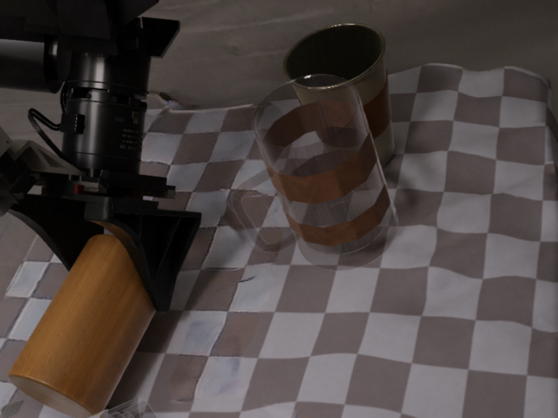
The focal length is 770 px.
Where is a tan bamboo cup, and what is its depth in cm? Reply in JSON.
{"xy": [105, 340], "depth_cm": 53.6}
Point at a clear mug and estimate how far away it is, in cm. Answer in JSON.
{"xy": [296, 132], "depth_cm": 58.5}
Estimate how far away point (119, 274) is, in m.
0.556
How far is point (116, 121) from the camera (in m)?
0.537
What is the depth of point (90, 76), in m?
0.534
